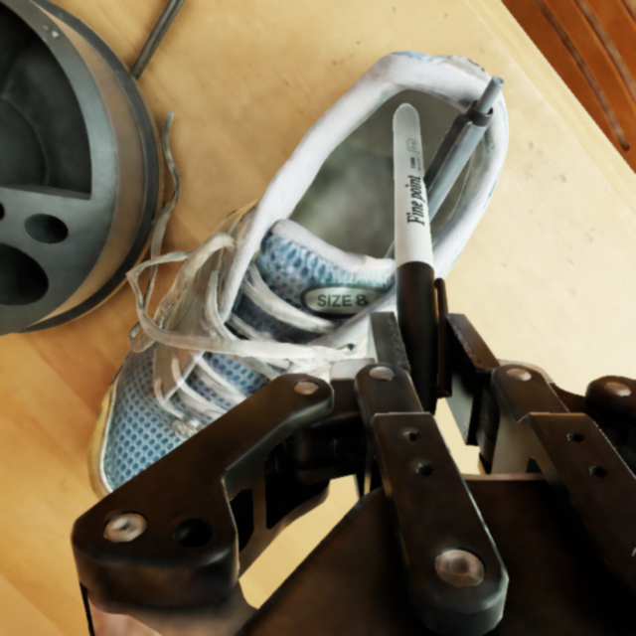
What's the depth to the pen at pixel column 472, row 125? Looks like 7.1 inches.
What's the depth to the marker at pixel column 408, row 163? Looks like 8.1 inches.
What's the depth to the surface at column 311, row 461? Looks like 4.8 inches.
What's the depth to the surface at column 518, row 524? Looks like 3.4 inches.
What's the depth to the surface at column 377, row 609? Looks like 2.8 inches.
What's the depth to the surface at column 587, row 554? Looks like 3.1 inches.
